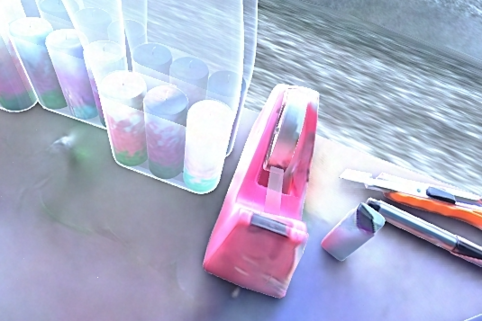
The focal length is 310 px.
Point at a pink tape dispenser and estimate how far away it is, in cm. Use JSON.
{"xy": [252, 206], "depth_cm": 25.5}
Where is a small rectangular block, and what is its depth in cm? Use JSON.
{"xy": [351, 235], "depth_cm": 26.9}
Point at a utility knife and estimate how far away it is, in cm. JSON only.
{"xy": [434, 198], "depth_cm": 35.3}
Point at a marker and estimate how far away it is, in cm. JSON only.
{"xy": [413, 228], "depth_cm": 32.7}
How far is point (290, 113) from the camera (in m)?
0.26
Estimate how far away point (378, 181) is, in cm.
36.0
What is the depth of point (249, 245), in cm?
22.7
